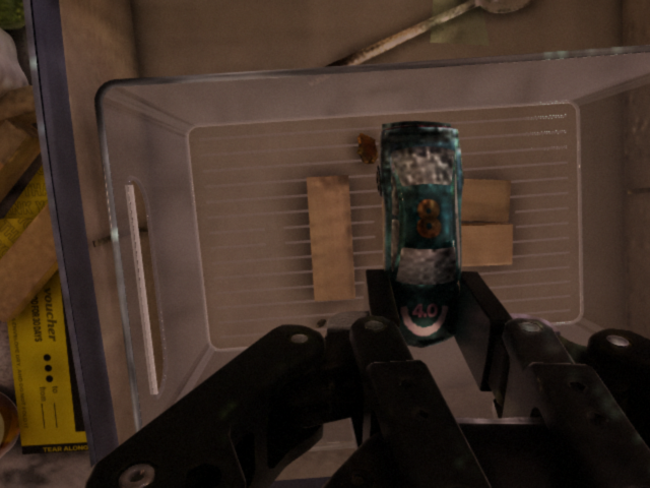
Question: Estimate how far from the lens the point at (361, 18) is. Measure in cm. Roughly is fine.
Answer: 31 centimeters

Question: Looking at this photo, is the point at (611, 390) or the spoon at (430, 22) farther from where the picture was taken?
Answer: the spoon at (430, 22)

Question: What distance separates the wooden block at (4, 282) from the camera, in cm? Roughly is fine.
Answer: 31 centimeters

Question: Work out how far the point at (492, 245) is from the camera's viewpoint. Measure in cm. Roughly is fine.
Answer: 31 centimeters

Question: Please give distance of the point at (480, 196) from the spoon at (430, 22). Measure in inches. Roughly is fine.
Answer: 4 inches

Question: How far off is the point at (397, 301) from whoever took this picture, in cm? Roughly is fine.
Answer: 16 centimeters

